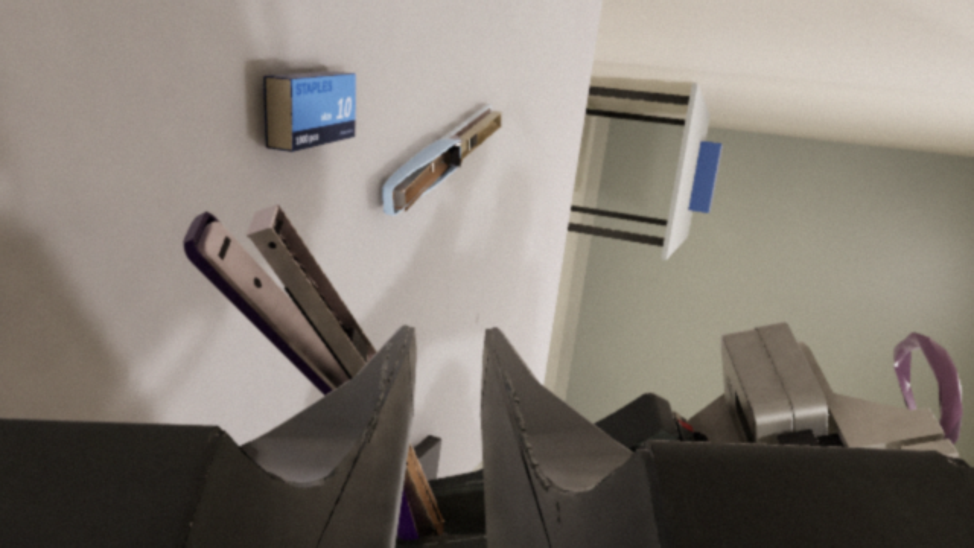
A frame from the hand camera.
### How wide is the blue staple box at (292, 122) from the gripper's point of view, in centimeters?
~3.0 centimeters

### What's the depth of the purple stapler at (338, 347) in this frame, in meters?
~0.210 meters

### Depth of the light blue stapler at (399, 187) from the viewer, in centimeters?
~38.9 centimeters

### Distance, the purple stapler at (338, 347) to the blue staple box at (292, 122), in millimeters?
~115 millimeters

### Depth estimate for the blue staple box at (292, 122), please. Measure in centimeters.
~28.3 centimeters

